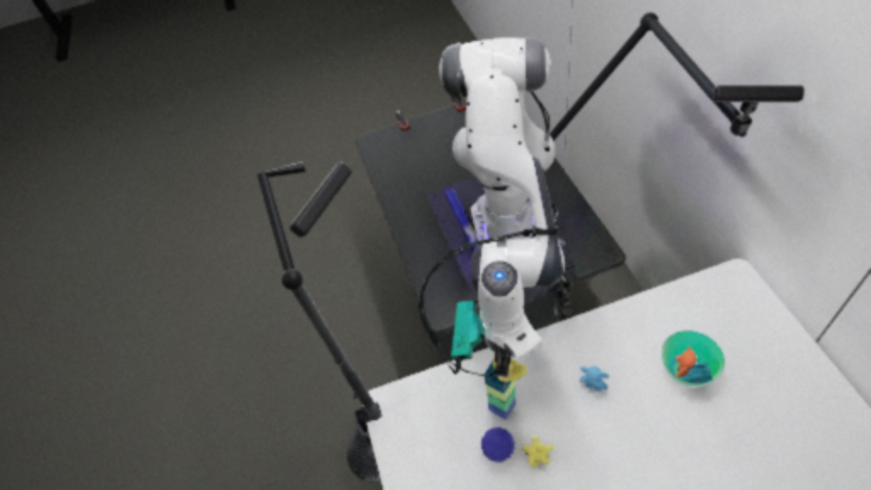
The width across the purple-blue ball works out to 0.08 meters.
